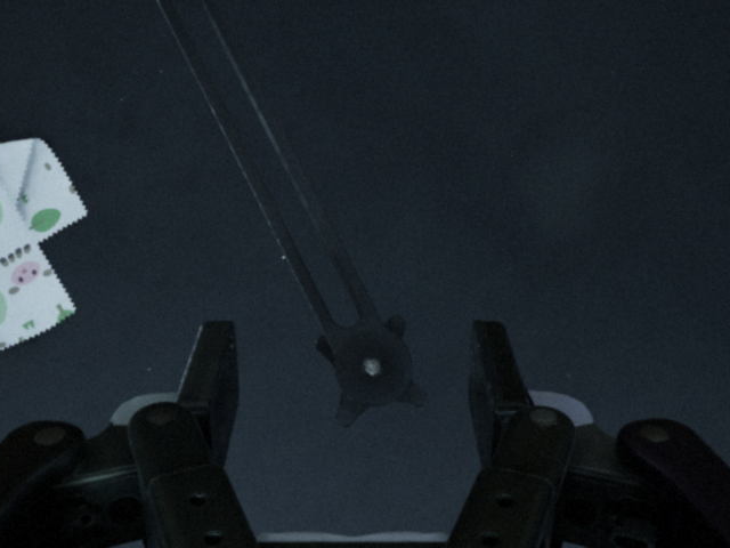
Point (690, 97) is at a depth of 53.7 centimetres.
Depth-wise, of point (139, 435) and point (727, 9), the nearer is point (139, 435).
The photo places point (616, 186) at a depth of 52.9 centimetres.
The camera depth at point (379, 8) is 54.1 centimetres.
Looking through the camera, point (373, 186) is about 52.7 centimetres away.
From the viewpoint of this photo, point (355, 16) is 54.0 centimetres away.
